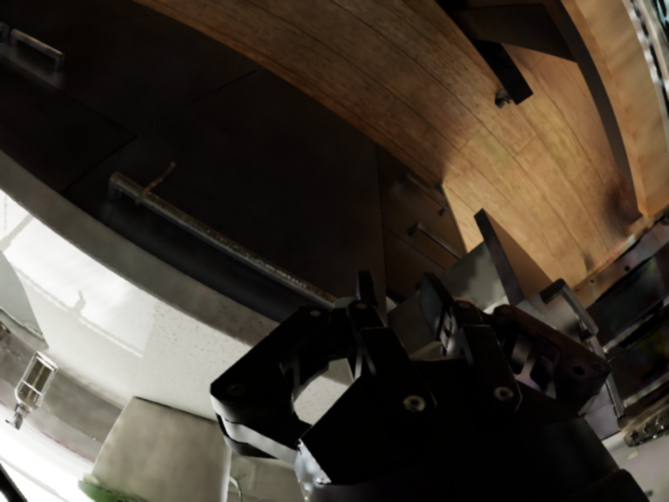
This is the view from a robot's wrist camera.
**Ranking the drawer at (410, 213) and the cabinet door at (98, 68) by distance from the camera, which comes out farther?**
the drawer

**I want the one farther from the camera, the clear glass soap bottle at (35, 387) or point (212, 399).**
the clear glass soap bottle at (35, 387)

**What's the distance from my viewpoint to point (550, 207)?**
approx. 1112mm

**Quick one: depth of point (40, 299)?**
approx. 270mm

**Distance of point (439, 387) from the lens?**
approx. 81mm

